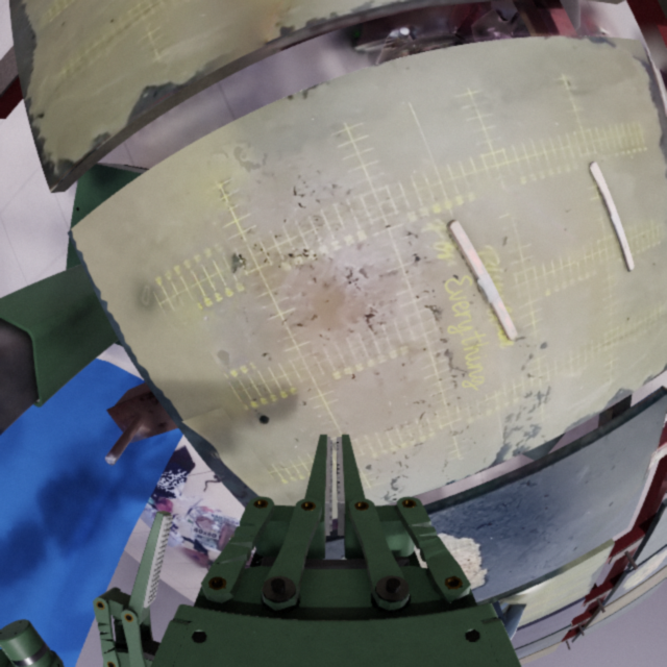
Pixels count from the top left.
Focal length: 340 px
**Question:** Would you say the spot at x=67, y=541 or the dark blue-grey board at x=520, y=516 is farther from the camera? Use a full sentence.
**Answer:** Of the two, the spot at x=67, y=541 and the dark blue-grey board at x=520, y=516, the farther is the spot at x=67, y=541.

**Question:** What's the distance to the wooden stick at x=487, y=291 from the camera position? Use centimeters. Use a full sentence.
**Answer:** The depth of the wooden stick at x=487, y=291 is 26.4 cm.

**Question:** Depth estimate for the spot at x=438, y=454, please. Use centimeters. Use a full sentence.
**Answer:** From the lens, the spot at x=438, y=454 is about 33.7 cm away.

